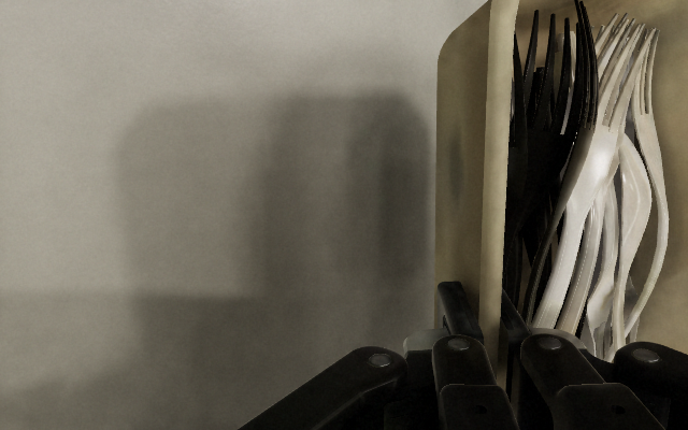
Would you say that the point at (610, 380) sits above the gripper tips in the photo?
No.

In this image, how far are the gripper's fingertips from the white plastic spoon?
About 8.5 centimeters straight-line.

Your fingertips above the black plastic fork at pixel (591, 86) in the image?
No.

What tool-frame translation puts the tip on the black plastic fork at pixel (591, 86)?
That's 3.7 centimeters to the right, 6.7 centimeters up and 1.7 centimeters forward.

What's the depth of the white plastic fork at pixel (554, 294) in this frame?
The white plastic fork at pixel (554, 294) sits about 18.7 centimeters away.

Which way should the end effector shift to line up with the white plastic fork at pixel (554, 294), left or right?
Right, I think.

